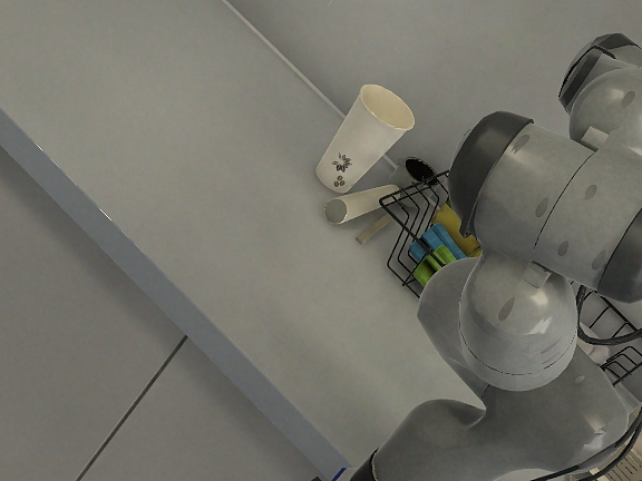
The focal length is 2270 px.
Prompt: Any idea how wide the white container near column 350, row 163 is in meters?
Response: Around 0.07 meters

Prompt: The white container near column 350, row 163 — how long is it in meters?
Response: Around 0.15 meters

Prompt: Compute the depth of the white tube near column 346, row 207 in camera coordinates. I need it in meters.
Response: Around 2.94 meters

